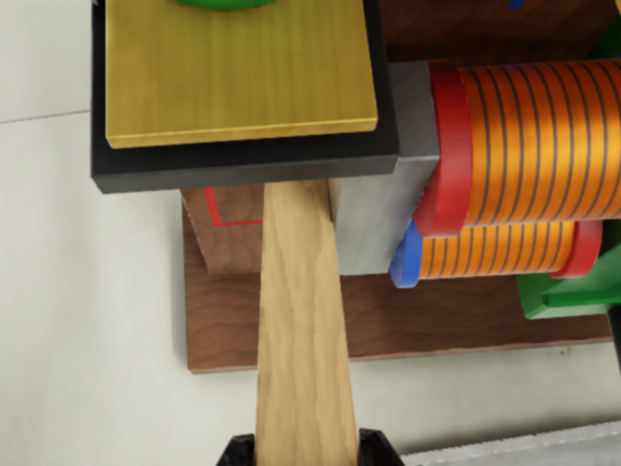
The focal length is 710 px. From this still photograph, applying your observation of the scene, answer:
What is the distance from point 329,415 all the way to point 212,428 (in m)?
0.171

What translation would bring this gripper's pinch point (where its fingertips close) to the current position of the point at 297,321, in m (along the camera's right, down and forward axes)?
(-0.002, -0.020, 0.000)

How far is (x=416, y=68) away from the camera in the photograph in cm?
10.5

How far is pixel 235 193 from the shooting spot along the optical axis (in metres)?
0.195

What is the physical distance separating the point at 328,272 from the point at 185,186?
0.049 meters

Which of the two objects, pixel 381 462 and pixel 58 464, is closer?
pixel 381 462

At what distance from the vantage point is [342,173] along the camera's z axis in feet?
0.257

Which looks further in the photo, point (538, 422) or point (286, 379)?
point (538, 422)

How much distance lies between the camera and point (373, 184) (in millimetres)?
109

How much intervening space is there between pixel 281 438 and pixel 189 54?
0.068 m

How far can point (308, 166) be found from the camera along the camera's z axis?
7.6 centimetres

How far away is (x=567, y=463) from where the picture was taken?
0.891 feet

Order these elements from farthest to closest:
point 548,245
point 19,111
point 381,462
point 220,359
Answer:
point 19,111
point 220,359
point 548,245
point 381,462

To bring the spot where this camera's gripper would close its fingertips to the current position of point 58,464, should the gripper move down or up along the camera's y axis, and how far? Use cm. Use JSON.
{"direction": "down", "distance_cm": 5.4}

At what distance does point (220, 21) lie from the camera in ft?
0.228

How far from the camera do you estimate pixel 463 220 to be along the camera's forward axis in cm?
10.9

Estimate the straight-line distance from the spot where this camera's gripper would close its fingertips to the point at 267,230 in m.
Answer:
0.036

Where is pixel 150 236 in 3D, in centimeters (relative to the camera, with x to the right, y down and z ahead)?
(-6.8, 0.2, 29.7)

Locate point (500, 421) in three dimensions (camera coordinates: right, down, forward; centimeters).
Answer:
(7.4, 7.4, 28.0)

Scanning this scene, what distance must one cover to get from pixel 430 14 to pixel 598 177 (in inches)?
1.60

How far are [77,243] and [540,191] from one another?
229 millimetres

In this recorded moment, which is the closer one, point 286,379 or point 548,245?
point 286,379

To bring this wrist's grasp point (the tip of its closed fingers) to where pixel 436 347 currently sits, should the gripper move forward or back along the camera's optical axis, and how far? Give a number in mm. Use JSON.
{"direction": "forward", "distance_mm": 152}

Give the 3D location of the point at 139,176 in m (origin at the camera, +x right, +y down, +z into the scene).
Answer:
(-0.018, -0.006, 0.074)

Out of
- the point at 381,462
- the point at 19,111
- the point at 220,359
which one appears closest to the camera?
the point at 381,462

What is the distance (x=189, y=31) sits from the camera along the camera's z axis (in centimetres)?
6.9
